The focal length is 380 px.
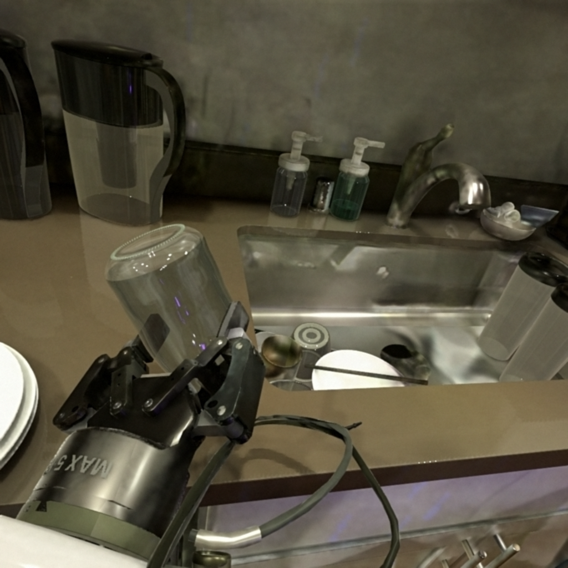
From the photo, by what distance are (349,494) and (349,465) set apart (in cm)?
8.0

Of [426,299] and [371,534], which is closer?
[371,534]

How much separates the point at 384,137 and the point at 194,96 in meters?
0.41

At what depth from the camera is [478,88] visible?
0.81 meters

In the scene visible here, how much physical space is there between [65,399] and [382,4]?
31.18 inches

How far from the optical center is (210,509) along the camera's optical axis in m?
0.38

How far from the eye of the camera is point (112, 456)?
0.638 feet

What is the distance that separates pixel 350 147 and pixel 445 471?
0.66 metres

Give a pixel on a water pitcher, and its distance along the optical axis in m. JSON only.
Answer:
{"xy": [127, 122], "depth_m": 0.556}

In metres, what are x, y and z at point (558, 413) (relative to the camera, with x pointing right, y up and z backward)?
(0.335, -0.158, -0.469)

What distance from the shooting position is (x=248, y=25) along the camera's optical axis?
26.37 inches

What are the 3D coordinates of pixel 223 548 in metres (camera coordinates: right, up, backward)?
(-0.027, -0.119, -0.173)

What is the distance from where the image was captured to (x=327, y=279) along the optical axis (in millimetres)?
859

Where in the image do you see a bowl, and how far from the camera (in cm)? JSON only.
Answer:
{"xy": [501, 217], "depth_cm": 95.8}

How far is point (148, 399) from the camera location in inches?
9.36

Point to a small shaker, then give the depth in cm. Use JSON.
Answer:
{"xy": [316, 201], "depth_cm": 82.6}

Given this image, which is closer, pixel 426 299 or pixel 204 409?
pixel 204 409

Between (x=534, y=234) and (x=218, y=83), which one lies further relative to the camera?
(x=534, y=234)

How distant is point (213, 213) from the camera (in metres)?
0.75

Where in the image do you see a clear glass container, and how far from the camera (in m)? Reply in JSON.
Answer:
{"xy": [168, 315], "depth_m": 0.258}

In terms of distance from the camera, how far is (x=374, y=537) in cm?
51.4

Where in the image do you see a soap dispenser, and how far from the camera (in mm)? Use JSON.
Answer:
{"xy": [293, 190], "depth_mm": 758}
